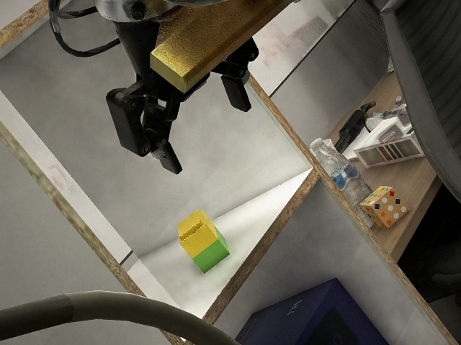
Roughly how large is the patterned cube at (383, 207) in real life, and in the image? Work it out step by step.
Real span: about 7.4 cm
Opposite edges: (370, 219), (399, 195)
Apparent span = sqrt((399 - 370)^2 + (219 - 195)^2) = 38 px
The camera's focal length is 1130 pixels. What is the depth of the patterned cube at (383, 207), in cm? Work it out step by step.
Distance from the camera = focal length * real span / apparent span = 1130 * 7.4 / 38 = 220.1 cm
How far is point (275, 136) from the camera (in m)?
1.17
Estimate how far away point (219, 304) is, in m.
1.00
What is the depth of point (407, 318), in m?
1.22
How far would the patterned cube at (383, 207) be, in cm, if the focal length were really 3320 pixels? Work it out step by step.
Distance from the camera = focal length * real span / apparent span = 3320 * 7.4 / 38 = 646.5 cm
